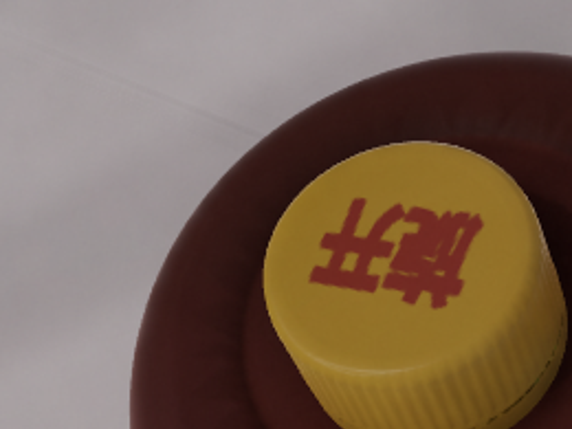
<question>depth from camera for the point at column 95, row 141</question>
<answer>Around 30.5cm.</answer>
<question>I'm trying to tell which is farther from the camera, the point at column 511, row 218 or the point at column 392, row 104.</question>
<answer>The point at column 392, row 104 is the more distant one.</answer>
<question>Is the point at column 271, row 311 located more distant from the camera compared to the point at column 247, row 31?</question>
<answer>no</answer>
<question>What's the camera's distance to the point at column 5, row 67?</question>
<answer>Estimated at 33.1cm.</answer>
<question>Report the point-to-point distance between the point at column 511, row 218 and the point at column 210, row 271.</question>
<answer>Estimated: 4.4cm.</answer>
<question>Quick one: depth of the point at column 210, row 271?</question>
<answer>It's roughly 15.9cm from the lens.</answer>
